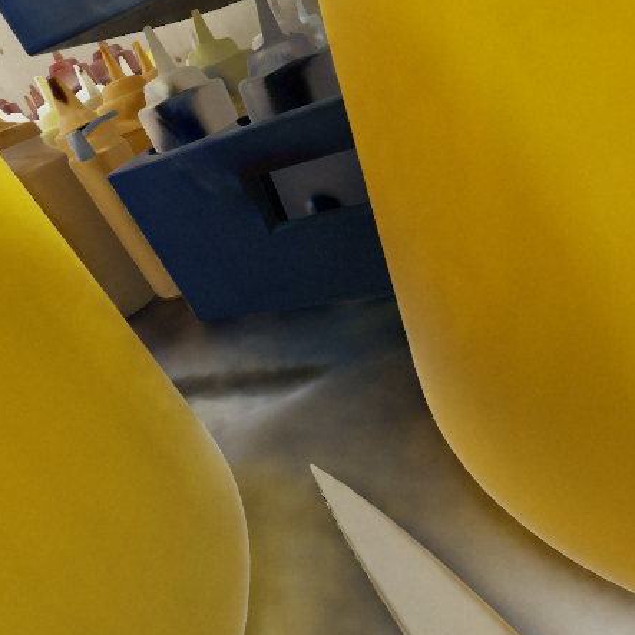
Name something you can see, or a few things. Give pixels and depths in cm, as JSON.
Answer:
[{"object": "sauce bottle", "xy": [194, 112], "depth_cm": 22.1}]

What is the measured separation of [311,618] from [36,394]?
0.12m

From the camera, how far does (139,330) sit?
12.49 inches

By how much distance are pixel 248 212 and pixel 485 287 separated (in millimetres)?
187

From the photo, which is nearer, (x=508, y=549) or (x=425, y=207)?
(x=425, y=207)

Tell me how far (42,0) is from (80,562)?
22.4 cm

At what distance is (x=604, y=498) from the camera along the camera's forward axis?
0.07 meters

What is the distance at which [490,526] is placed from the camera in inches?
5.30

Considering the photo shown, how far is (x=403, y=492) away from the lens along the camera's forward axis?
0.15 meters

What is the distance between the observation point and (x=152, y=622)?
80mm

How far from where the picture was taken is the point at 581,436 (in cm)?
6.7

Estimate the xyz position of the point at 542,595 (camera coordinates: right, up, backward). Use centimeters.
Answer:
(6.4, -7.9, -11.7)

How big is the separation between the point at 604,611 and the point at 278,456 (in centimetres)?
12.0

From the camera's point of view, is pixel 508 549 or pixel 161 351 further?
pixel 161 351

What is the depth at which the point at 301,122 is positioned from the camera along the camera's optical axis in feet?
0.62

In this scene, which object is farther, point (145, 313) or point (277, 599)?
point (145, 313)

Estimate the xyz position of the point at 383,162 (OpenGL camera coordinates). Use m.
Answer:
(0.012, 0.028, -0.071)

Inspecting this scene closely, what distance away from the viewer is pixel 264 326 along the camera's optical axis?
0.874 ft
